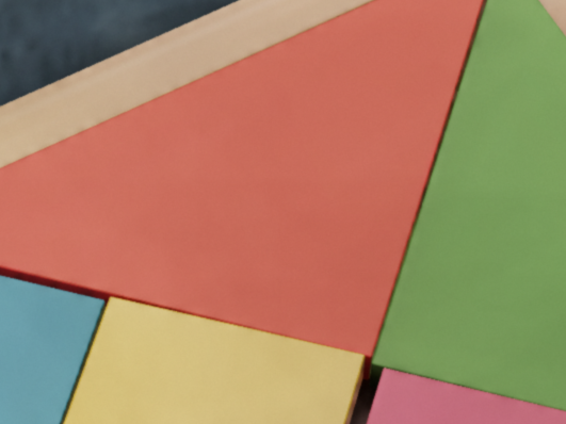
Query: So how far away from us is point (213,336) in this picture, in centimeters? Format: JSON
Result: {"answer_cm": 34.8}
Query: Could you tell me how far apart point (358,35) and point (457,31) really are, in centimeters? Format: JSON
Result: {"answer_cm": 1.4}
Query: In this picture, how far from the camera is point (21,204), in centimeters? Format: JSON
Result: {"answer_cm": 35.8}
